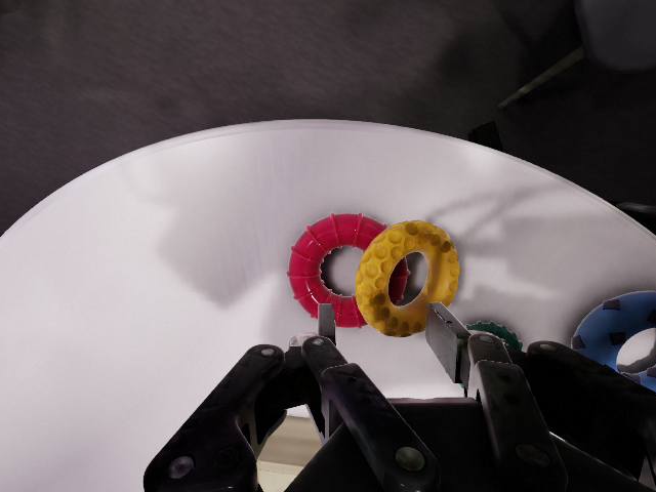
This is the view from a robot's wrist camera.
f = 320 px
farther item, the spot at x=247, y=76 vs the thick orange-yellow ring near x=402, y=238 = The spot at x=247, y=76
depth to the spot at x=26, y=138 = 129.9 centimetres
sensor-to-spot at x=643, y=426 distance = 8.8 centimetres
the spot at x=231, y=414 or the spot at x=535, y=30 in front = The spot at x=231, y=414
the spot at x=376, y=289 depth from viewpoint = 21.6 centimetres
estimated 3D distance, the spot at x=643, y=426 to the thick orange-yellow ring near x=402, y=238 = 14.4 centimetres
